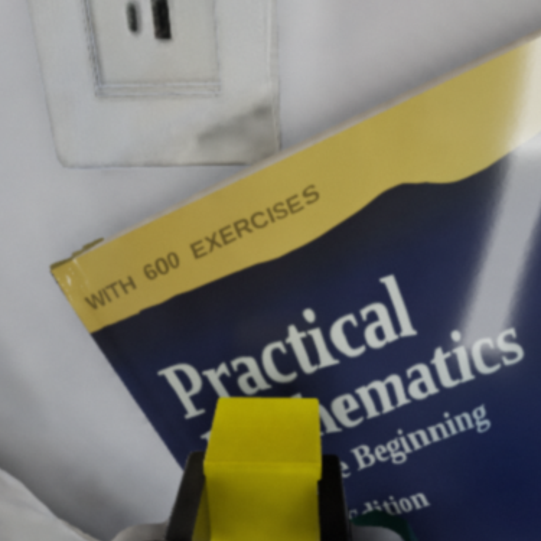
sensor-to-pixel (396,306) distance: 7 inches
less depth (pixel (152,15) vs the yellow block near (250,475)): The yellow block near (250,475)
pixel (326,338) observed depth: 7 inches
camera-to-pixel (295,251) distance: 7 inches
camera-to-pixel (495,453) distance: 7 inches
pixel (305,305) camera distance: 7 inches
